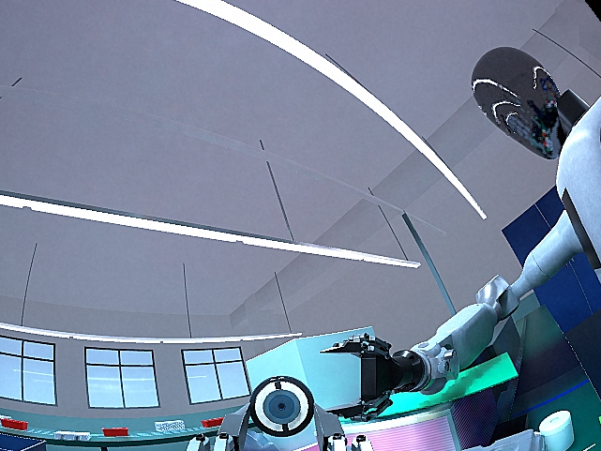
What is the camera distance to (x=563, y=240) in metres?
0.38

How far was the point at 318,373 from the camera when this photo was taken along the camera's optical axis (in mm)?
812

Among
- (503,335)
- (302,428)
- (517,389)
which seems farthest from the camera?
(503,335)

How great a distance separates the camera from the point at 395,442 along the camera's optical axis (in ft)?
1.25

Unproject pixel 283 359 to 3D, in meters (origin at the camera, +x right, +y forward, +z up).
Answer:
(-0.057, 0.868, -0.483)

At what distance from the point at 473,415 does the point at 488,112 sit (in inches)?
23.50

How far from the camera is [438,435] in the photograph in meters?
0.33

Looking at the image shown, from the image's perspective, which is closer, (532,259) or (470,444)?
(470,444)

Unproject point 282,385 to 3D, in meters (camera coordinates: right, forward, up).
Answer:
(-0.012, 0.175, -0.122)

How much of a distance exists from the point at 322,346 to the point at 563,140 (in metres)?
0.93

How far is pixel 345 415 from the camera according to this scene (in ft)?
0.74

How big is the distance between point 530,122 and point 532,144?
0.135 feet

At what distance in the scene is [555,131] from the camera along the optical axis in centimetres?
26.5

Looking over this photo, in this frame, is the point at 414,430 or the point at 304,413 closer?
the point at 304,413

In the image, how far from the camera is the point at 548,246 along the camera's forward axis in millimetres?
419

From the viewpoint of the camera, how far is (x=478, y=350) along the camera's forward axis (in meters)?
0.42

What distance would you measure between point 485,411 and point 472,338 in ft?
0.74

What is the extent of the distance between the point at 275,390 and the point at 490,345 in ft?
3.26

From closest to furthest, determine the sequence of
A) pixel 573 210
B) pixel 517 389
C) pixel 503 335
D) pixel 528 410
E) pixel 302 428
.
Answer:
pixel 302 428 < pixel 573 210 < pixel 528 410 < pixel 517 389 < pixel 503 335

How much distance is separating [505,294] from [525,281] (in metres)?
0.07

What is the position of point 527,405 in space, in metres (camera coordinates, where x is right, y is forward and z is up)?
(0.660, 0.425, -0.490)

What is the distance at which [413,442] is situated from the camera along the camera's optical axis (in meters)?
0.35
